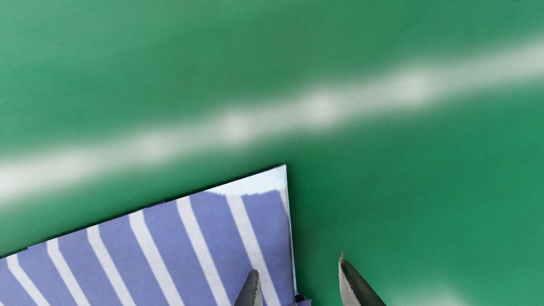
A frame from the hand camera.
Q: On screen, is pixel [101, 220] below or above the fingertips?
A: above
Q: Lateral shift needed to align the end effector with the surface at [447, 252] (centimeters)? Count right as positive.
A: 8.5
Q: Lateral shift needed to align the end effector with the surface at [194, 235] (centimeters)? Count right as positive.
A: -5.2
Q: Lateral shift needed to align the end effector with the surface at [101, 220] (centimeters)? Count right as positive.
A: -10.8
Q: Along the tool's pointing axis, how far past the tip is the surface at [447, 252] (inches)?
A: 0.8
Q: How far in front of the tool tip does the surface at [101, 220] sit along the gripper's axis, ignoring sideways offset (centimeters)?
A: 2.5
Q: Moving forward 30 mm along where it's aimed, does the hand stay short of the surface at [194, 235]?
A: no
